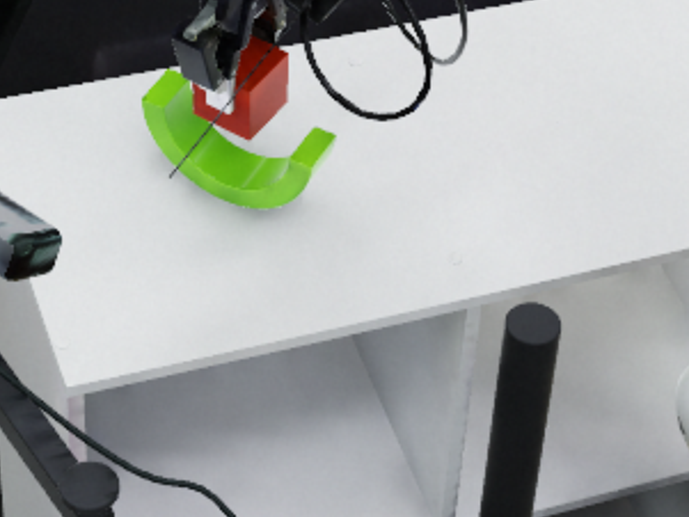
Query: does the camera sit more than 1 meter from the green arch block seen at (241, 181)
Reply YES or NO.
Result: YES
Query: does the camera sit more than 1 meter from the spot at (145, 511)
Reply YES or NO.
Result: YES
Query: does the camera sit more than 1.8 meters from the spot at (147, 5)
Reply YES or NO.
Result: YES
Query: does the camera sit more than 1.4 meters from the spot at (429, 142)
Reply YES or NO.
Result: YES
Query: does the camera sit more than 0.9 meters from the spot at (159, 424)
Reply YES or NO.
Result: YES
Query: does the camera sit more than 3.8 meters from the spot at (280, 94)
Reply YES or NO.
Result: NO
